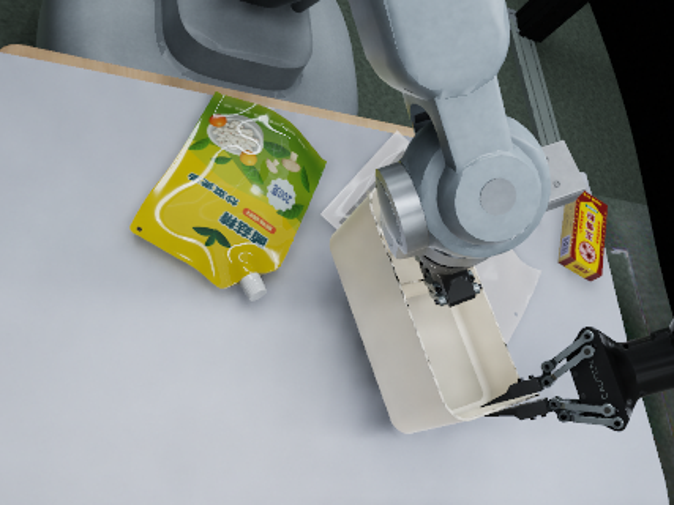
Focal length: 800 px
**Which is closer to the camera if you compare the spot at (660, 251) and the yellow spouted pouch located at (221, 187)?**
The yellow spouted pouch located at (221, 187).

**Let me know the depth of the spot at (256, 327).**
About 79.3 cm.

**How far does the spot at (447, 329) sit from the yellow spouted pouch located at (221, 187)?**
About 27.7 cm.

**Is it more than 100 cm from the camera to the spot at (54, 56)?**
No.

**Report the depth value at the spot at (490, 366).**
About 82.6 cm.

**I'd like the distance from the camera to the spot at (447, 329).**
About 83.9 cm.

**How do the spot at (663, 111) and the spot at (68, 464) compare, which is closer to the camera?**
The spot at (68, 464).

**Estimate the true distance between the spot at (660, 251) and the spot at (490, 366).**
About 155.2 cm.

